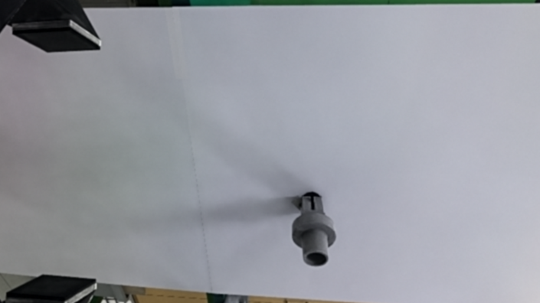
the spot at pixel (434, 87) sideways correction	30 cm to the right
the spot at pixel (11, 89) alignment move from the gripper's centerline	32 cm to the left / 11 cm up
the spot at pixel (416, 8) L-R distance from jaws	26 cm to the right
fingertip approach distance the spot at pixel (416, 8)	22 cm
wrist-cam vertical offset from the tool axis to the spot at pixel (434, 87)	10 cm up
the spot at pixel (11, 89) offset from the fingertips along pointing direction	28 cm
the spot at pixel (416, 8) vertical offset from gripper line, gripper frame	18 cm up
